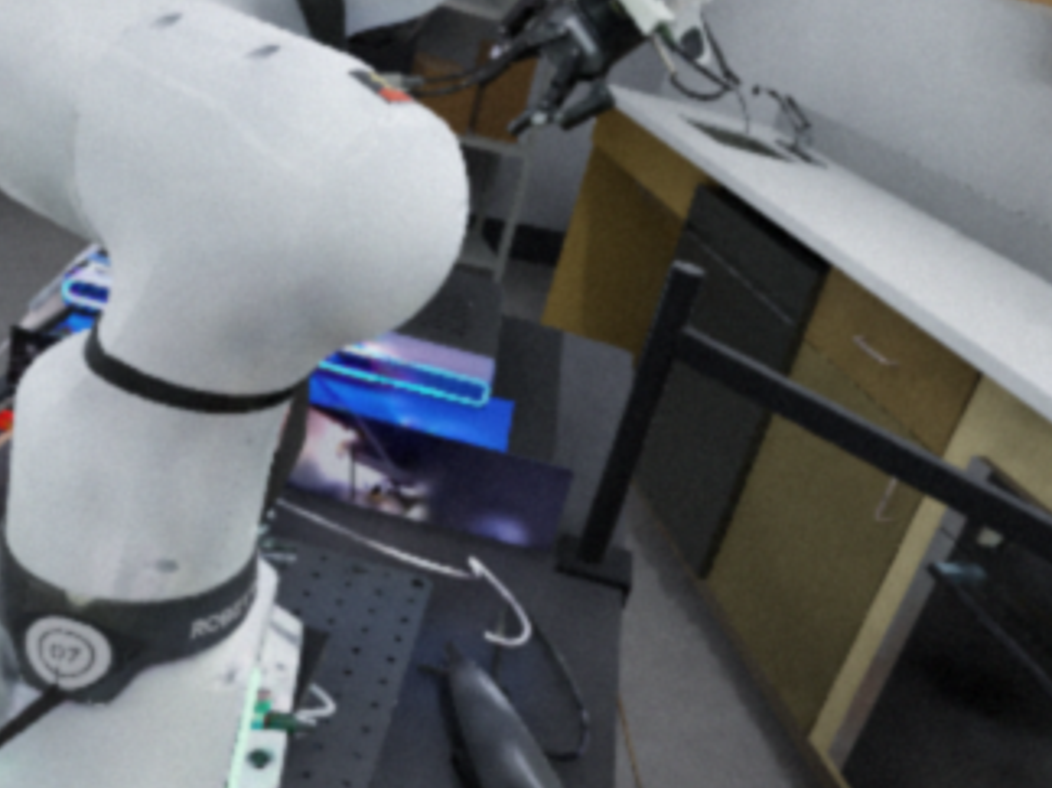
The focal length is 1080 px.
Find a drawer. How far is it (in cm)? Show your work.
Position in the image: (867, 346)
Opposite edges: (866, 390), (915, 323)
Size in the image = sqrt((915 - 866)^2 + (390 - 323)^2) = 83 px
Real size: about 14.7 cm
Distance = focal length * real size / size in the image = 1080 * 14.7 / 83 = 191.3 cm
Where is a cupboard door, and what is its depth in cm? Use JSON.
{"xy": [809, 499], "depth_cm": 199.6}
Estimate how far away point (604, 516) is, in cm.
96.2
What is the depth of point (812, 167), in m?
2.87
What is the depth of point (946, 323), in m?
1.69
